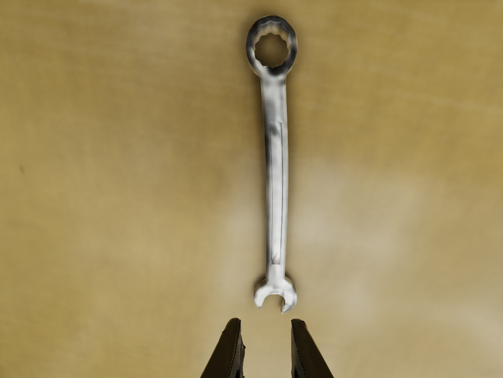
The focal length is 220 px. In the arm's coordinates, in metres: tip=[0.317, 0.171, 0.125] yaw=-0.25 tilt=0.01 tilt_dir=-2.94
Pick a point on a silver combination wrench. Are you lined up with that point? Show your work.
Silver combination wrench: pixel (277, 257)
Spot straight below the gripper: (265, 244)
Gap right in the picture ~ 0.007 m
Gap up in the picture ~ -0.004 m
Picture right, in the arm's axes = (cos(yaw), sin(yaw)) = (cos(-0.25), sin(-0.25)) = (0.969, -0.247)
Picture up, in the arm's axes = (-sin(yaw), cos(yaw)) = (0.247, 0.969)
Move = gap right * picture right + gap up * picture up = 0.007 * (0.969, -0.247) + (-0.004) * (0.247, 0.969) = (0.006, -0.006) m
Target = tip + move = (0.317, 0.171) + (0.006, -0.006) = (0.323, 0.165) m
Length of the move = sqrt(0.006**2 + (-0.006)**2) = 0.008 m
Lined up (within 0.02 m)? 0.008 < 0.02, so yes
